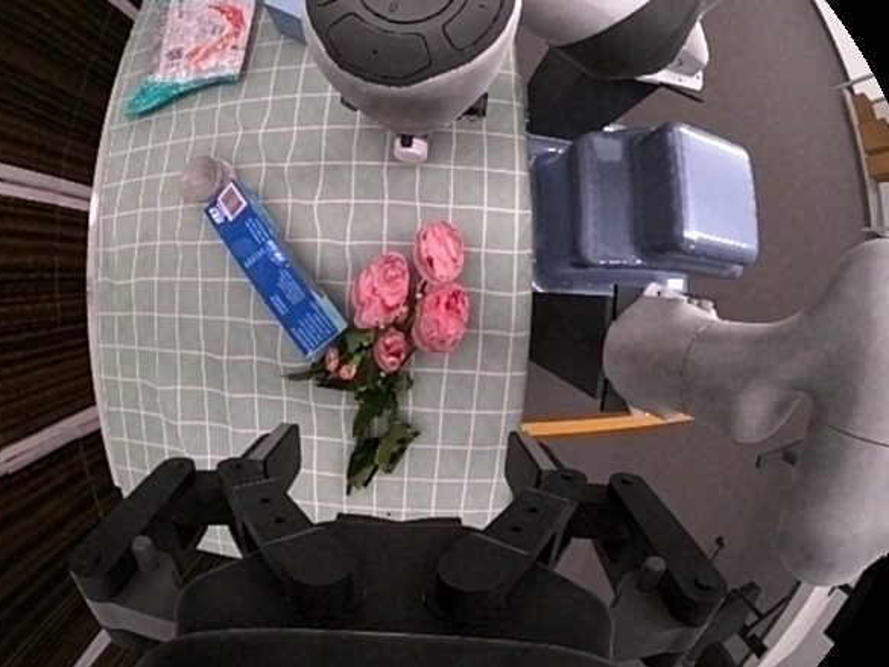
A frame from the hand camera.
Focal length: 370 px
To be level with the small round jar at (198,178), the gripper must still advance 24.3 cm.
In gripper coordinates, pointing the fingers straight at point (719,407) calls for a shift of 27.6 cm right and 3.1 cm down.
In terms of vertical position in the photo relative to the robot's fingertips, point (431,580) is further down.
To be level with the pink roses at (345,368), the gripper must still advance 22.7 cm.
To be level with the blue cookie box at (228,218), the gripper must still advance 22.2 cm.
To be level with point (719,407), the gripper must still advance 8.8 cm.
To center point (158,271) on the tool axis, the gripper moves 34.0 cm left and 9.4 cm up.
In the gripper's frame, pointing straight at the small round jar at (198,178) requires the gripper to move up.
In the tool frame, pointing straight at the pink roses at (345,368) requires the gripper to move down.
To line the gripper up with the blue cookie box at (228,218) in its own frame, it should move 19.4 cm left and 14.3 cm up.
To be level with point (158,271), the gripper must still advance 27.9 cm.
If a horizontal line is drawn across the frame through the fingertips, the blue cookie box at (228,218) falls above it.
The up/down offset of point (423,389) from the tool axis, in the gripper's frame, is 5.8 cm down.
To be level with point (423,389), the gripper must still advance 28.5 cm.
